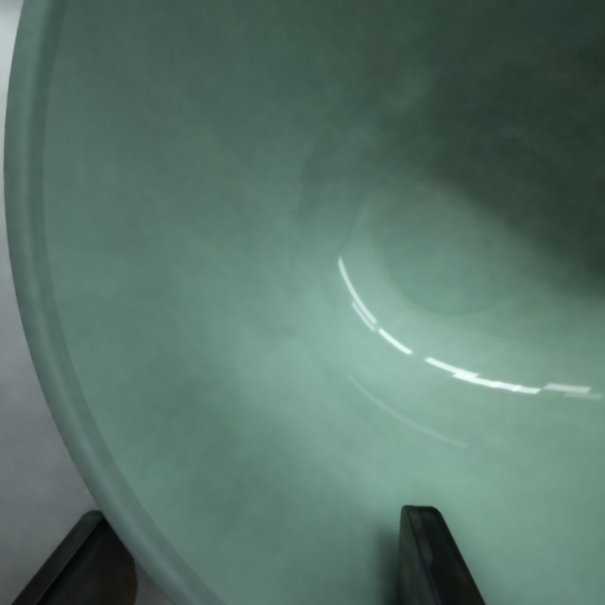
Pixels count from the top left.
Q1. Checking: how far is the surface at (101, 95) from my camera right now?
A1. 6 centimeters

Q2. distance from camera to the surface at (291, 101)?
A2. 10 centimeters

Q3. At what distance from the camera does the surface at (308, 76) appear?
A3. 10 centimeters

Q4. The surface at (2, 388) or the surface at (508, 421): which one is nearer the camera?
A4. The surface at (508, 421)

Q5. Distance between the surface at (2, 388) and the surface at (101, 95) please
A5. 12 centimeters

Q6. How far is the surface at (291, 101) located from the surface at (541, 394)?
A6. 11 centimeters

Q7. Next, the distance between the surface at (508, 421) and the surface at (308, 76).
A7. 11 centimeters

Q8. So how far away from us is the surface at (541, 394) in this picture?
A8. 11 centimeters

